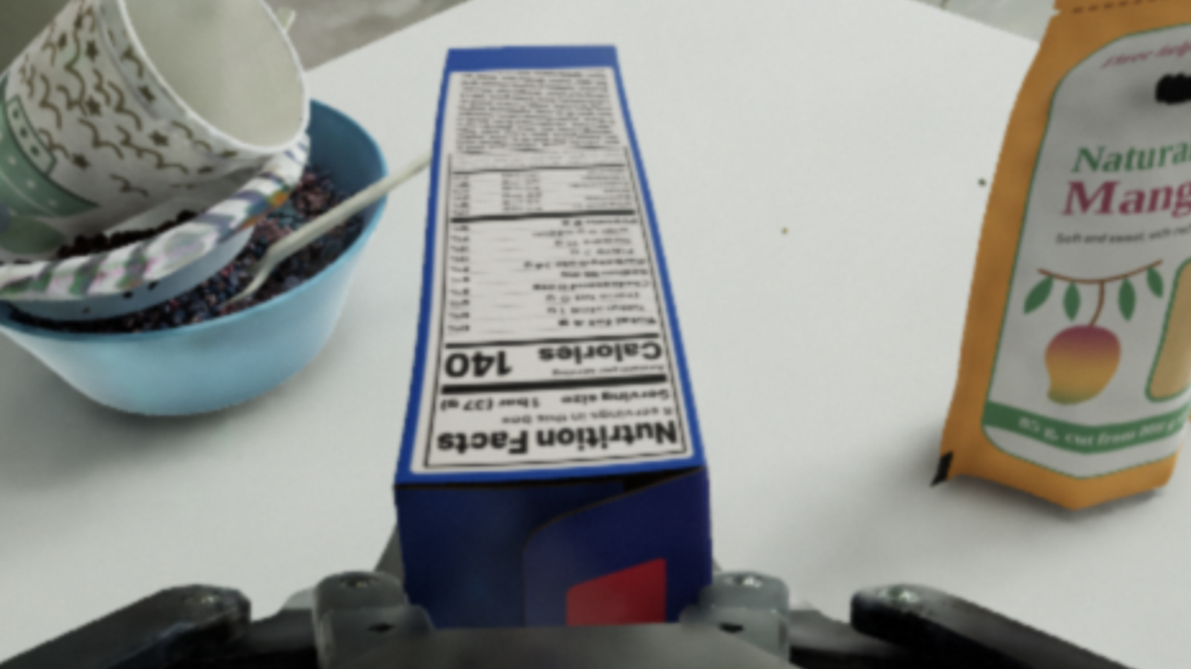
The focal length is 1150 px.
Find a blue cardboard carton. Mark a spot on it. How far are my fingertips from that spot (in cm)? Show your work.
Where the fingertips would meet: at (546, 580), depth ≈ 19.8 cm
Blue cardboard carton: at (582, 416), depth ≈ 14.7 cm
Ahead = object depth − fingertip depth = 14.7 − 19.8 = -5.1 cm
Right of the fingertips ≈ 0.4 cm
Down from the fingertips ≈ -3.3 cm
Straight-line distance = √(ahead² + right² + down²) = √((-5.1)² + 0.4² + (-3.3)²) = 6.1 cm
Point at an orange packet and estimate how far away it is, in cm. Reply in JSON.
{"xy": [1130, 160], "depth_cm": 34.0}
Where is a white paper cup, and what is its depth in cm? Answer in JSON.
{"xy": [236, 62], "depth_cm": 44.9}
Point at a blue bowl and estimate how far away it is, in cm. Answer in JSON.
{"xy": [290, 329], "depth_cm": 43.2}
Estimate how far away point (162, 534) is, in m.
0.413
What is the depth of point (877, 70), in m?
0.665
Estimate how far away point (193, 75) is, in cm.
45.4
